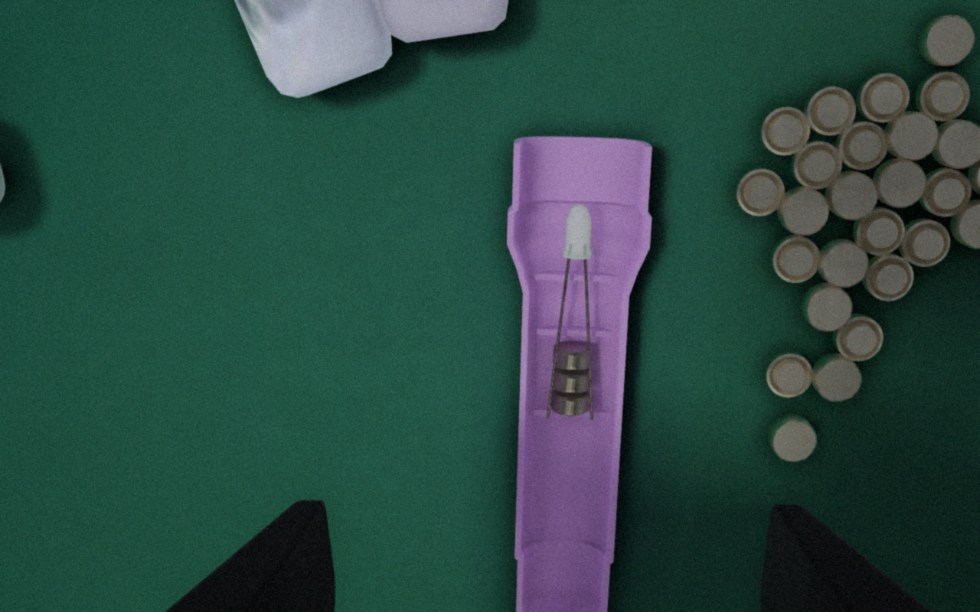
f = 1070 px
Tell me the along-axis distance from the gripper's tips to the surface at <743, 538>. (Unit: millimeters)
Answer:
Around 58 mm to go.
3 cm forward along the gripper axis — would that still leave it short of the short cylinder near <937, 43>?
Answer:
yes
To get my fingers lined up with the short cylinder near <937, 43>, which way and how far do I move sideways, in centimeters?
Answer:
Maybe 6.1 cm to the right.
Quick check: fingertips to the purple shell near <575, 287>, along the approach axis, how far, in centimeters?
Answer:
About 6.8 cm, forward only.
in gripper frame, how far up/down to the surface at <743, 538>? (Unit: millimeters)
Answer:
The gripper should go 50 mm down.
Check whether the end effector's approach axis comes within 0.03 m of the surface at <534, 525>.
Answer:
no
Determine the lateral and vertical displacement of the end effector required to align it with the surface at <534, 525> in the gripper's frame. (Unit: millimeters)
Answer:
The gripper should go 1 mm to the left and 47 mm down.
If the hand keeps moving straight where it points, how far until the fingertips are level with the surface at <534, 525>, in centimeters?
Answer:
5.7 cm along the approach axis.
